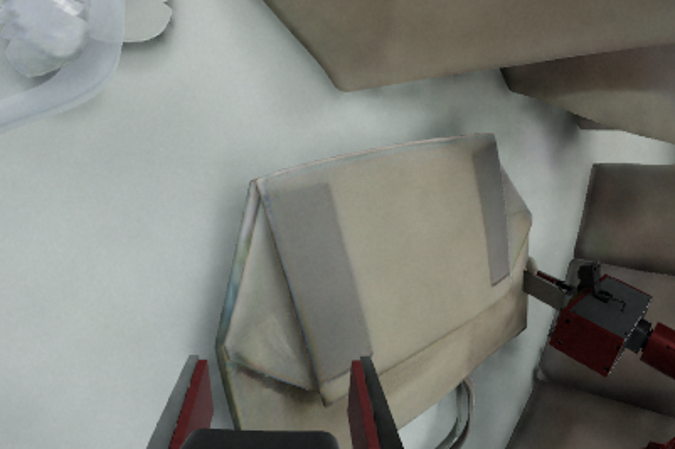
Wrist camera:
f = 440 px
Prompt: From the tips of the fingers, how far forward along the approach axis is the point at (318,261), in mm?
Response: 140

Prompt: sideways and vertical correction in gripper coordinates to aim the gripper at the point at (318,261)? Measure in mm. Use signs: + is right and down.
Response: [21, 10]

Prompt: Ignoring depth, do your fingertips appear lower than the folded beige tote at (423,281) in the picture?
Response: yes

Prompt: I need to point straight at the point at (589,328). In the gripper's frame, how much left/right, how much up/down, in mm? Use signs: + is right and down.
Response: [288, 102]

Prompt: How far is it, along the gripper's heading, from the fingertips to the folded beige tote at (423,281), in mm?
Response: 187

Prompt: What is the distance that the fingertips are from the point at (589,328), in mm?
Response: 355

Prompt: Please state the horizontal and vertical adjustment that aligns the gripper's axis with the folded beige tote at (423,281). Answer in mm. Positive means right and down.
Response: [107, 48]

